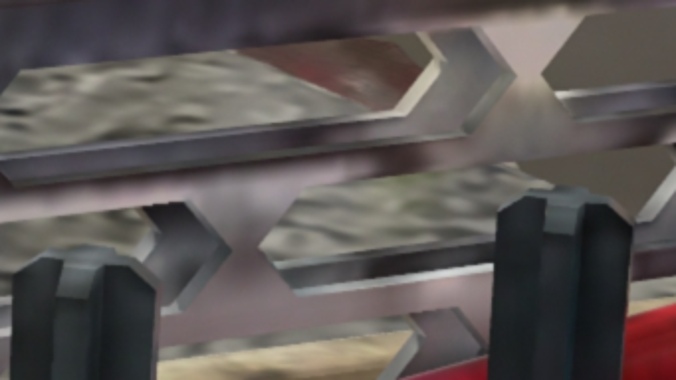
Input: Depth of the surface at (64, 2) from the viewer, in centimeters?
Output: 44.3
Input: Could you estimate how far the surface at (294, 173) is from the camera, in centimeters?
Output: 46.5
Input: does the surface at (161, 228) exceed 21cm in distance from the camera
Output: yep
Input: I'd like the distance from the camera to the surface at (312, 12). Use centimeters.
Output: 46.1
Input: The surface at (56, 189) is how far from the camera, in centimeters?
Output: 44.9
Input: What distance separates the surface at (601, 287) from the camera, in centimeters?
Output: 43.4
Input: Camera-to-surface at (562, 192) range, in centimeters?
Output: 43.5
